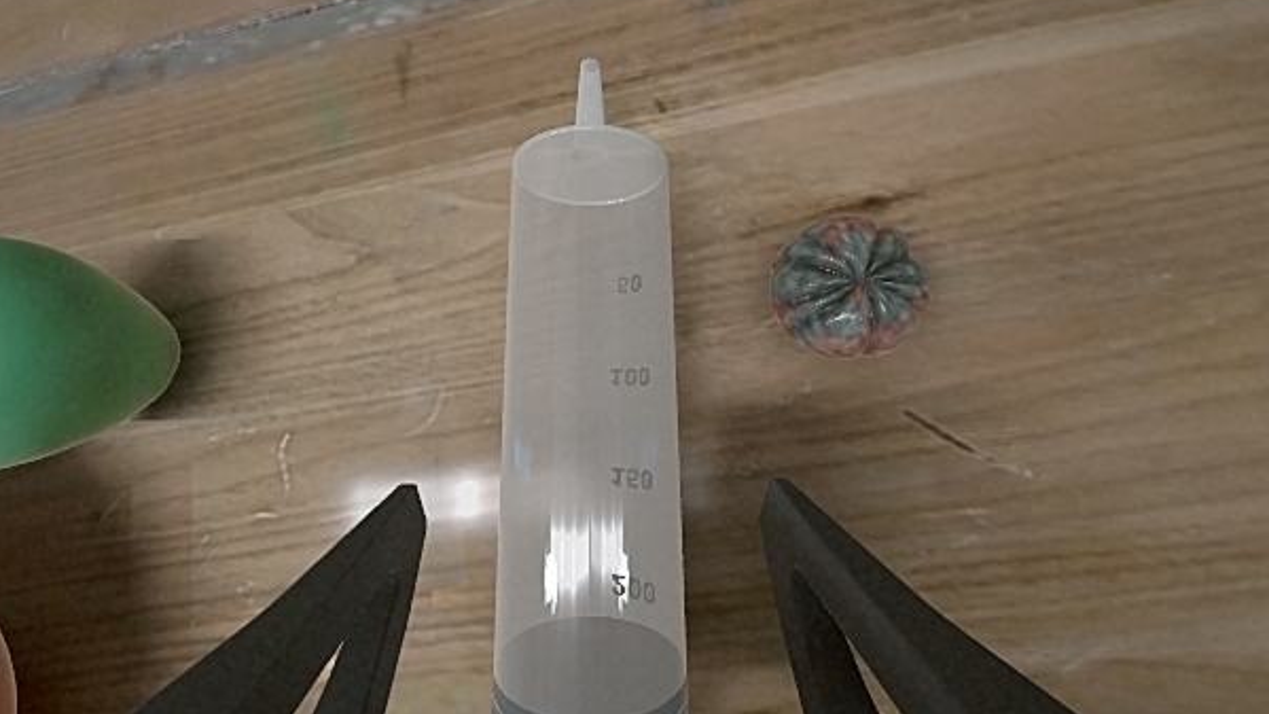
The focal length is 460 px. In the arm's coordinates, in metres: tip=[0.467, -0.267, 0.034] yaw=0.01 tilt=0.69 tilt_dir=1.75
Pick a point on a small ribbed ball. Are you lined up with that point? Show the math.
Small ribbed ball: at (873, 293)
Going straight down, the gripper lands at: (593, 496)
Error right in the image ~ 0.070 m
Error up in the image ~ 0.046 m
Image right, in the arm's axes = (cos(yaw), sin(yaw)) = (cos(0.01), sin(0.01)) = (1.000, 0.010)
Image up, in the arm's axes = (-sin(yaw), cos(yaw)) = (-0.010, 1.000)
Move = error right * image right + error up * image up = 0.070 * (1.000, 0.010) + 0.046 * (-0.010, 1.000) = (0.070, 0.047) m
Target = tip + move = (0.467, -0.267) + (0.070, 0.047) = (0.537, -0.220) m
Distance to move = sqrt(0.070**2 + 0.047**2) = 0.084 m
Lined up (within 0.02 m)? 0.084 >= 0.02, so no
